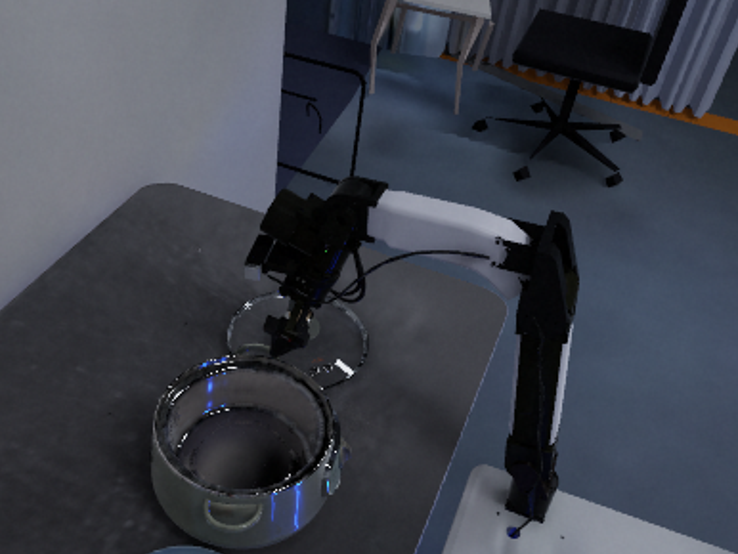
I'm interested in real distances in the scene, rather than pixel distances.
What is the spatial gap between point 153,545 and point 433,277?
2.380 feet

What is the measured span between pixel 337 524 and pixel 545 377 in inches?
14.00

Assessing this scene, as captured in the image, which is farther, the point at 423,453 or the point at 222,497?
the point at 423,453

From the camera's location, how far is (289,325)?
1.026m

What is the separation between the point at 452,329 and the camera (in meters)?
1.439

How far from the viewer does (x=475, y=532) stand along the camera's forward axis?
1.128 metres

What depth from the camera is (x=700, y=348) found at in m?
2.629

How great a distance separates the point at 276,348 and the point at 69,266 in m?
0.550

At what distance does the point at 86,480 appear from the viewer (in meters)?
1.108

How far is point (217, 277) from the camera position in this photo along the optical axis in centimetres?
146.4

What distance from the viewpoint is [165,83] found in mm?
1624

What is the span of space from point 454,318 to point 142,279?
561mm

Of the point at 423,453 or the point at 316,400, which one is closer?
the point at 316,400

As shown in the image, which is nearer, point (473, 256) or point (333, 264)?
point (473, 256)

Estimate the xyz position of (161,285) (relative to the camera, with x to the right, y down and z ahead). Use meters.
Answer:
(-0.370, 0.015, 1.430)

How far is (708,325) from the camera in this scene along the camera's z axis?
2719 millimetres

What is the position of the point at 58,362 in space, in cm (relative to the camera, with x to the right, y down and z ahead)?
(-49.5, 13.6, 126.4)
